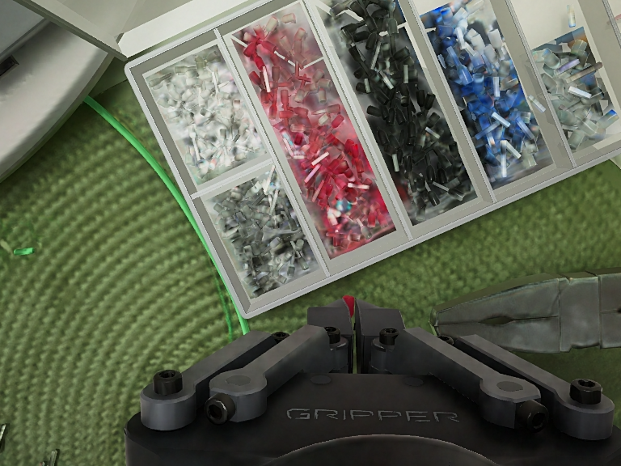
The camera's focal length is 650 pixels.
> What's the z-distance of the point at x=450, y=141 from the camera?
The camera's distance to the point at x=450, y=141 comes out to 26.0 centimetres.
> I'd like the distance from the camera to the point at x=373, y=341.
The image puts the point at x=373, y=341 at a depth of 16.6 centimetres.
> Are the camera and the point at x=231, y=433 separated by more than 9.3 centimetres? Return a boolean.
True
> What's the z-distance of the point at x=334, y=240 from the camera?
Judging by eye, the point at x=334, y=240 is 26.6 centimetres from the camera.
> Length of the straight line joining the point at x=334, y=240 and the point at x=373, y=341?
The 3D distance between the point at x=334, y=240 and the point at x=373, y=341 comes to 10.3 centimetres.
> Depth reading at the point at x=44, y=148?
The camera sees the point at x=44, y=148 at a depth of 27.7 centimetres.
